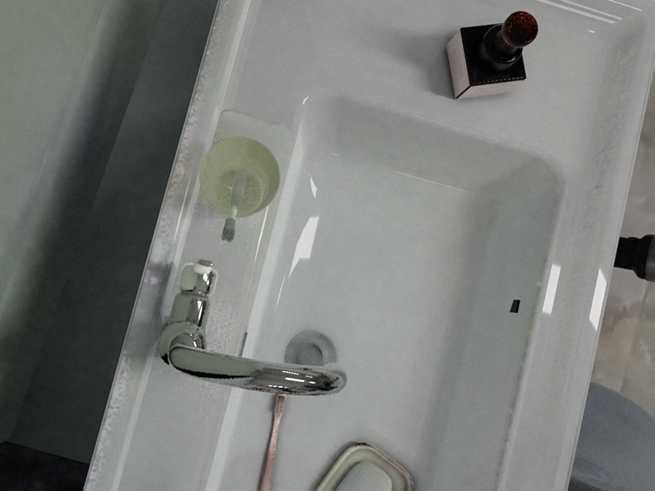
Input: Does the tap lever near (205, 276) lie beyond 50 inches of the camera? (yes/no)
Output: no
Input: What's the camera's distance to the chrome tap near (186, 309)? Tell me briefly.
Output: It's about 25.6 inches away.
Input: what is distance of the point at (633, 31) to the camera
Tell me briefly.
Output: Roughly 32.4 inches.
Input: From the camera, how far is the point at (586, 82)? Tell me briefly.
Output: 32.5 inches, roughly.
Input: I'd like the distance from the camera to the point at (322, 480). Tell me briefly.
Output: About 34.8 inches from the camera.
